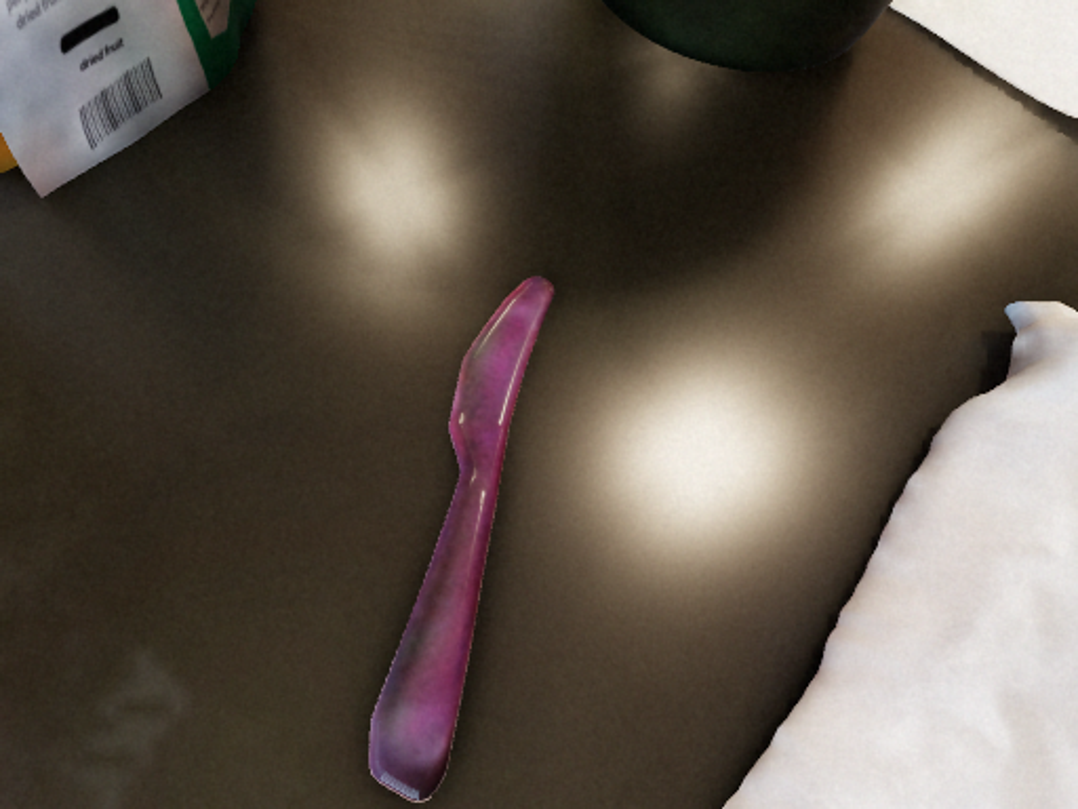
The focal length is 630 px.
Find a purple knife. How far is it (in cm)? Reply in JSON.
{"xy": [409, 748], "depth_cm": 17.2}
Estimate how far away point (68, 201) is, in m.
0.244
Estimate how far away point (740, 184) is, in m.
0.288
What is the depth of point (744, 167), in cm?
29.3
